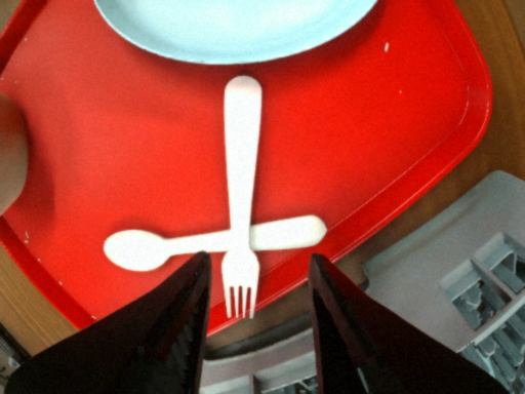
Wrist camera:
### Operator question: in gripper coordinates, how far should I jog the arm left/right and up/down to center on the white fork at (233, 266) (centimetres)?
Left: 2.0 centimetres, down: 5.4 centimetres

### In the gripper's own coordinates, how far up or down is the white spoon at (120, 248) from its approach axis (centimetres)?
Down: 4.7 centimetres

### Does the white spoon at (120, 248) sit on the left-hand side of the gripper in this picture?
Yes

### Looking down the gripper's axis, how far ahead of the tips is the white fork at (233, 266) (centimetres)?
~5.5 centimetres

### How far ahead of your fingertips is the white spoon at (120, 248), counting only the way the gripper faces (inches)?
~2.3 inches

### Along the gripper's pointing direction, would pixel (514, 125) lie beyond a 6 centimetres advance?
Yes

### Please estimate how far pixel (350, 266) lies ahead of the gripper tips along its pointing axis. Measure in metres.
~0.068 metres

